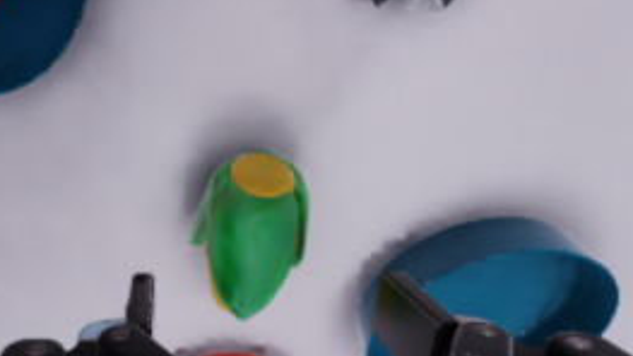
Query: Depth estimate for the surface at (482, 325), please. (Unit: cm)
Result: 13.5 cm
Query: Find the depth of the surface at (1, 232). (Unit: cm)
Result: 20.8 cm
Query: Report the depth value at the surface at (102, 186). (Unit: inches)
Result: 8.2 in
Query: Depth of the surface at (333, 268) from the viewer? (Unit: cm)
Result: 26.6 cm
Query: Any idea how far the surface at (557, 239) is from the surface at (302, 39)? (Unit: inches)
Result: 5.6 in
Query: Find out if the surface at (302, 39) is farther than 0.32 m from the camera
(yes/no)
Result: No
